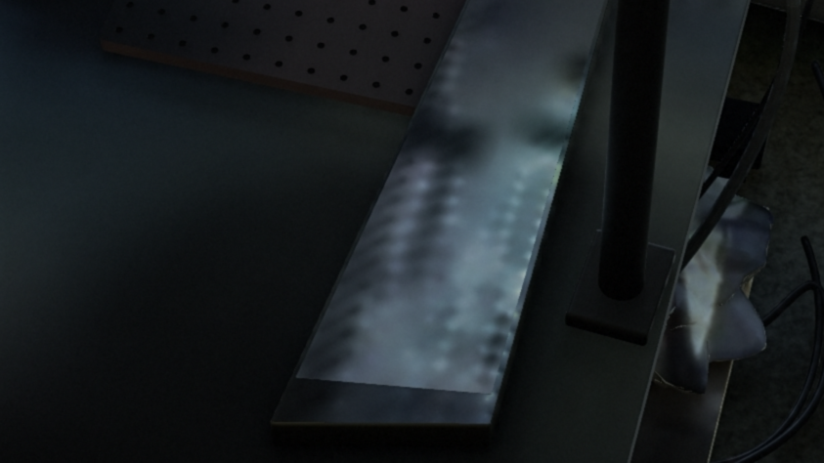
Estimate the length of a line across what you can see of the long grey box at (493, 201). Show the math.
True size ≈ 12.8 cm
Edges: (394, 156), (550, 228)
Size in pixels = √((550 − 394)² + (228 − 156)²) = 172 px
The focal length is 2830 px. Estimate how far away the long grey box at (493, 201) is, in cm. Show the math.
Distance = focal length × true size ÷ size in pixels = 2830 × 12.8 ÷ 172 = 210.6 cm
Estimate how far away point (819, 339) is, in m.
2.77
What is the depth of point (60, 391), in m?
1.97
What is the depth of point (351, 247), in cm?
200.9
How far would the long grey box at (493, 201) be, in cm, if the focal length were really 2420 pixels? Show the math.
Distance = focal length × true size ÷ size in pixels = 2420 × 12.8 ÷ 172 = 180.1 cm
